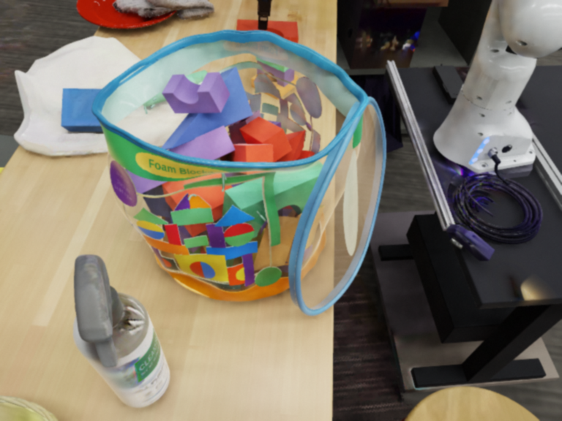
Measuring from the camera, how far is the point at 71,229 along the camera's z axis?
2.360 ft

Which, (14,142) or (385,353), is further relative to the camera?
(14,142)

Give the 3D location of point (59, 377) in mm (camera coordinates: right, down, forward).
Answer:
(-284, 215, 573)

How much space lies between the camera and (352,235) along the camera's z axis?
2.092 ft

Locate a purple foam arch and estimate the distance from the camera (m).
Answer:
(205, 95), 0.568 m

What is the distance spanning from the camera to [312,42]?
112.0cm

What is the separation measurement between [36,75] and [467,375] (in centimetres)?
149.4

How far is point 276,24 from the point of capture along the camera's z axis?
3.586 feet

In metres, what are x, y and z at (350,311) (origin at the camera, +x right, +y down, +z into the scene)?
(0.271, 0.397, 1.748)

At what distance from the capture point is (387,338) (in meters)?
1.685

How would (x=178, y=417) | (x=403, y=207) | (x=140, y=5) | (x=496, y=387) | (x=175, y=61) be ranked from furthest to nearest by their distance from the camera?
1. (x=403, y=207)
2. (x=496, y=387)
3. (x=140, y=5)
4. (x=175, y=61)
5. (x=178, y=417)

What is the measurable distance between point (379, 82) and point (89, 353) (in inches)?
77.99

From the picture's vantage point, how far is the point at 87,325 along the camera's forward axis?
13.59 inches

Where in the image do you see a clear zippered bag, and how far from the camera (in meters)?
(202, 212), 0.535 meters

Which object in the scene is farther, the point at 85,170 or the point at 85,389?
the point at 85,170

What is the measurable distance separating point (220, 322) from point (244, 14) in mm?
876

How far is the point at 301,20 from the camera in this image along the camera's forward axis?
1184 mm

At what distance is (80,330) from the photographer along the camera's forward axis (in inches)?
13.67

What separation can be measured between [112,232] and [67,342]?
186mm
